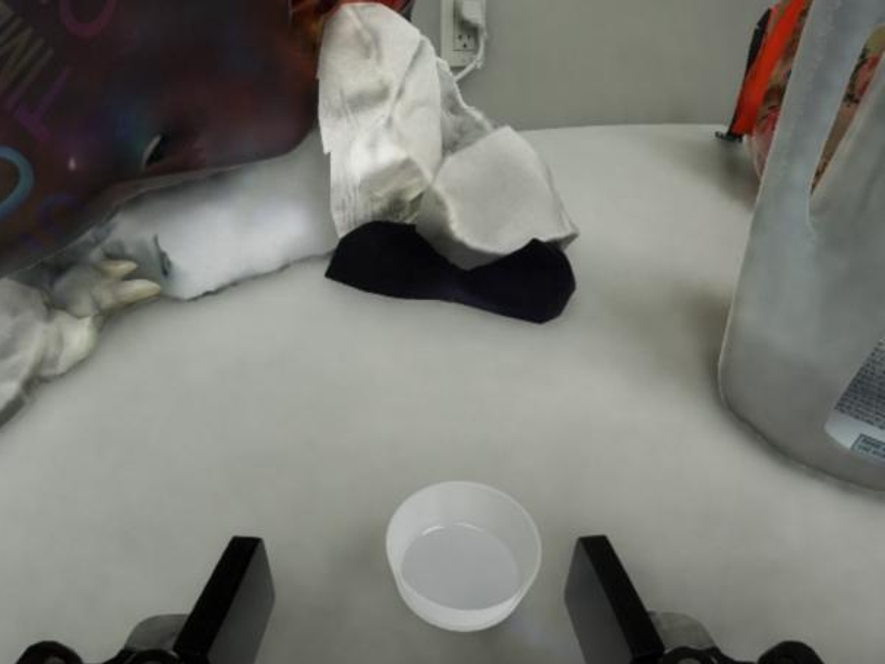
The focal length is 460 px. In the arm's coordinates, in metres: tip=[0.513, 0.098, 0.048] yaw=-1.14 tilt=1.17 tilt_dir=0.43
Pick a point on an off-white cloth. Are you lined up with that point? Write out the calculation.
Off-white cloth: at (474, 201)
Spot straight below the gripper: (420, 606)
Error right in the image: about 0.033 m
Error up in the image: about 0.191 m
Image right, in the arm's axes = (cos(yaw), sin(yaw)) = (cos(-1.14), sin(-1.14)) = (0.418, -0.909)
Image up, in the arm's axes = (-sin(yaw), cos(yaw)) = (0.909, 0.418)
Move = error right * image right + error up * image up = 0.033 * (0.418, -0.909) + 0.191 * (0.909, 0.418) = (0.187, 0.050) m
Goal = tip + move = (0.513, 0.098) + (0.187, 0.050) = (0.700, 0.148) m
Length of the move = sqrt(0.187^2 + 0.050^2) = 0.194 m
Lined up (within 0.02 m)? 0.194 >= 0.02, so no
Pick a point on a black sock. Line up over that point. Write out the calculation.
Black sock: at (536, 280)
Spot straight below the gripper: (420, 606)
Error right in the image: about 0.062 m
Error up in the image: about 0.149 m
Image right, in the arm's axes = (cos(yaw), sin(yaw)) = (cos(-1.14), sin(-1.14)) = (0.418, -0.909)
Image up, in the arm's axes = (-sin(yaw), cos(yaw)) = (0.909, 0.418)
Move = error right * image right + error up * image up = 0.062 * (0.418, -0.909) + 0.149 * (0.909, 0.418) = (0.161, 0.006) m
Goal = tip + move = (0.513, 0.098) + (0.161, 0.006) = (0.674, 0.104) m
Length of the move = sqrt(0.161^2 + 0.006^2) = 0.161 m
Already lined up (within 0.02 m)? 0.161 >= 0.02, so no
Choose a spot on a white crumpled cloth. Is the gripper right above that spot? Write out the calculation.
White crumpled cloth: at (405, 122)
Spot straight below the gripper: (420, 606)
Error right in the image: about -0.004 m
Error up in the image: about 0.200 m
Image right, in the arm's axes = (cos(yaw), sin(yaw)) = (cos(-1.14), sin(-1.14)) = (0.418, -0.909)
Image up, in the arm's axes = (-sin(yaw), cos(yaw)) = (0.909, 0.418)
Move = error right * image right + error up * image up = -0.004 * (0.418, -0.909) + 0.200 * (0.909, 0.418) = (0.180, 0.087) m
Goal = tip + move = (0.513, 0.098) + (0.180, 0.087) = (0.693, 0.185) m
Length of the move = sqrt(0.180^2 + 0.087^2) = 0.200 m
Lined up (within 0.02 m)? 0.200 >= 0.02, so no
